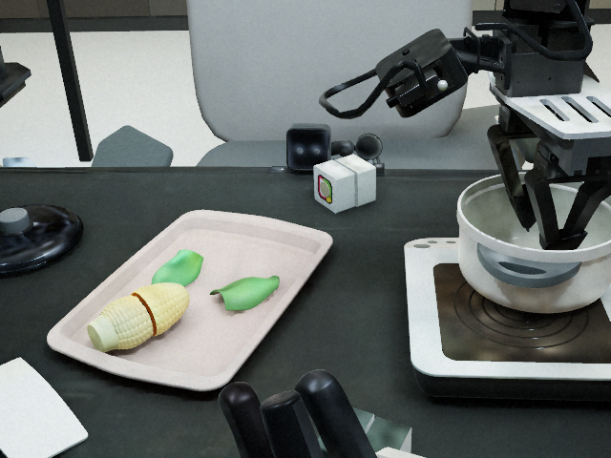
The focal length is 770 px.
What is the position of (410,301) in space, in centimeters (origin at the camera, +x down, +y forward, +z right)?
(5.1, 54.3, 7.5)

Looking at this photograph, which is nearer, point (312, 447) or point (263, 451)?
point (312, 447)

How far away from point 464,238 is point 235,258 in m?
0.211

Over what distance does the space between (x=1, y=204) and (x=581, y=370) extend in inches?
22.25

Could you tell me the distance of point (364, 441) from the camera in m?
0.268

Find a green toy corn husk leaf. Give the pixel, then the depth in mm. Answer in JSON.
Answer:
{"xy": [233, 292], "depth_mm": 592}

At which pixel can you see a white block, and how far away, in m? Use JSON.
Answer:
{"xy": [365, 180], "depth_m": 0.720}

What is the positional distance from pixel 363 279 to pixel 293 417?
14.81 inches

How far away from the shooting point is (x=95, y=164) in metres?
1.235

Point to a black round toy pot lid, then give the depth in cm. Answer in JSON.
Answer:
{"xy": [31, 246], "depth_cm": 66.4}

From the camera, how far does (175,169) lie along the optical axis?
2.692 ft

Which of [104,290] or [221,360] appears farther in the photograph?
[104,290]

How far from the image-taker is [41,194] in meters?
0.780

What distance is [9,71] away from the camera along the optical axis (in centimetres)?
104.0

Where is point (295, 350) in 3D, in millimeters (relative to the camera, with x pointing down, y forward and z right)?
(87, 553, -7)

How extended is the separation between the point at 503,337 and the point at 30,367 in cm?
32.7

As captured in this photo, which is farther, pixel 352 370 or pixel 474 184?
pixel 474 184

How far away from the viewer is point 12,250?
2.164 ft

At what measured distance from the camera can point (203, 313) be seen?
23.26 inches

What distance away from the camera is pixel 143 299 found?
55.0 cm

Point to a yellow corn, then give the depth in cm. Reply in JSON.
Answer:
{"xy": [120, 326], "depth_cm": 53.6}

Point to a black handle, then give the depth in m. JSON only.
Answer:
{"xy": [280, 426], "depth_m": 0.255}
